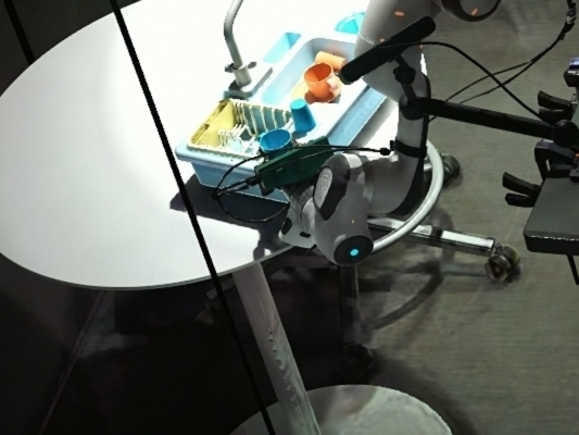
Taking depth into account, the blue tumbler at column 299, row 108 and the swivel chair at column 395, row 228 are 1.4 metres apart.
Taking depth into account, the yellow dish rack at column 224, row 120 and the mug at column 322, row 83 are 0.2 metres apart.
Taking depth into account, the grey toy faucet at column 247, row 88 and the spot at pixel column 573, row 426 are 1.2 metres apart.
